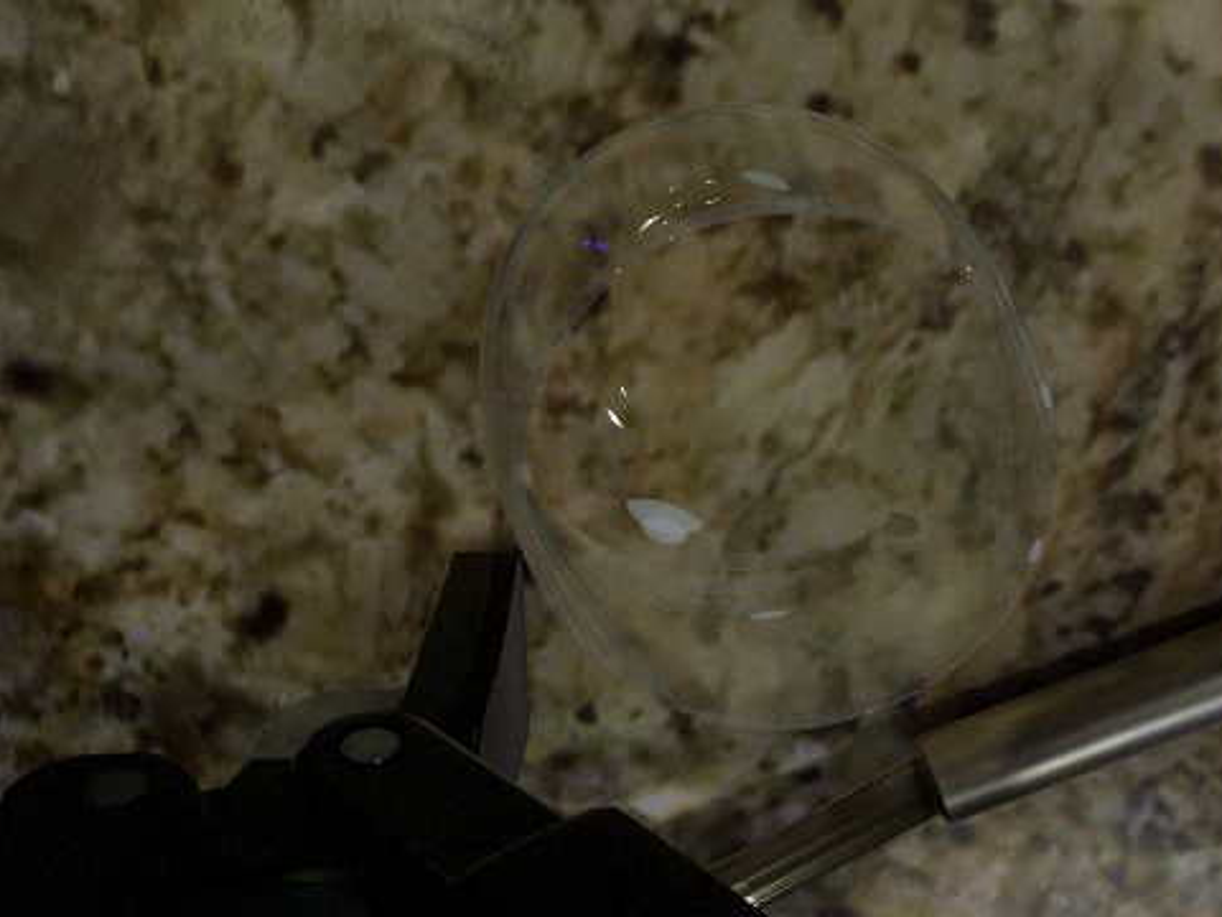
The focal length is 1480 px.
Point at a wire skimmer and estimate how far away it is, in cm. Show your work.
Pixel: (1083, 709)
Edges: (1009, 700), (1044, 789)
Size in the image = sqrt((1044 - 1009)^2 + (789 - 700)^2) = 96 px
Real size ≈ 1.8 cm
Distance from the camera = focal length * real size / size in the image = 1480 * 1.8 / 96 = 27.8 cm
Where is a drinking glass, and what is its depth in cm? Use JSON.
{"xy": [686, 403], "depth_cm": 27.4}
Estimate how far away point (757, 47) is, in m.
0.266
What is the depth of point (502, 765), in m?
0.137
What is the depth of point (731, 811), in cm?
30.5
